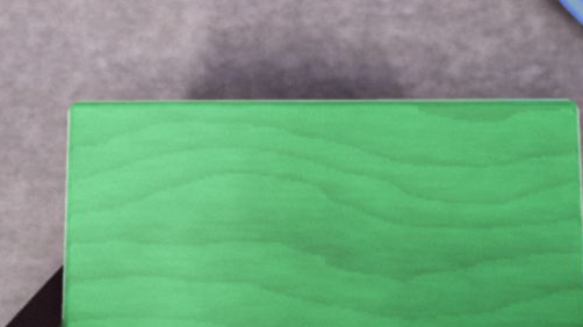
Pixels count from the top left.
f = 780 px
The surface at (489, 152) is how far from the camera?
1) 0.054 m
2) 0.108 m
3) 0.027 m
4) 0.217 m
2)
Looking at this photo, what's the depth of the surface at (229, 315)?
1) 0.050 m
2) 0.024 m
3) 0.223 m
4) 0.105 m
4)
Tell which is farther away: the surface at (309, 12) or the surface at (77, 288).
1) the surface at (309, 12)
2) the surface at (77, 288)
1)
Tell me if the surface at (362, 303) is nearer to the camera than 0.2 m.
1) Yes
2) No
1)
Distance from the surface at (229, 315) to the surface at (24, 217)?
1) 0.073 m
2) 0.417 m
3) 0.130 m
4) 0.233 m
1)
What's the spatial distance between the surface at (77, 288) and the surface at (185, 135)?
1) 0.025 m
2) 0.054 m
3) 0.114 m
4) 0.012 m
1)
